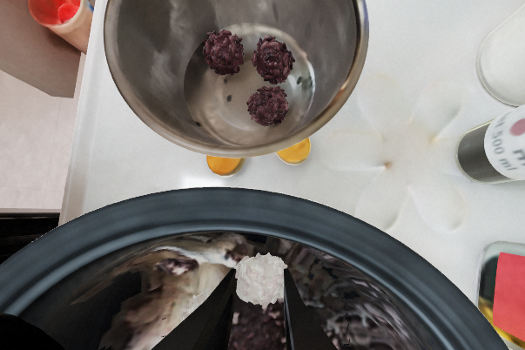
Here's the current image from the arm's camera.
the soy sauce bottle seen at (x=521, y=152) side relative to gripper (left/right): right
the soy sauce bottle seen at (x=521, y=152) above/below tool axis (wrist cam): up: 2.7 inches
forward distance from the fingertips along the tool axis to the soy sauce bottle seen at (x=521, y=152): 2.3 inches
